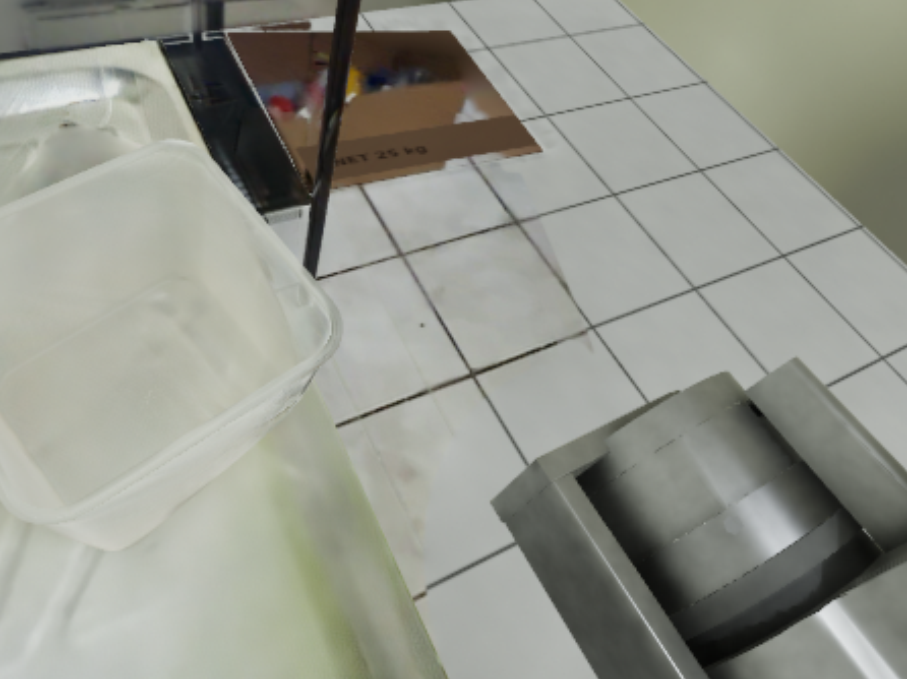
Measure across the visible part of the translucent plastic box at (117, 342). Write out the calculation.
True span ~ 14.2 cm
Opposite edges: (2, 206), (224, 469)
Apparent span = sqrt((224 - 2)**2 + (469 - 206)**2) = 344 px
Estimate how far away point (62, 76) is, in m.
0.451
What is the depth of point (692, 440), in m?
0.179
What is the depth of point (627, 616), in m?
0.162
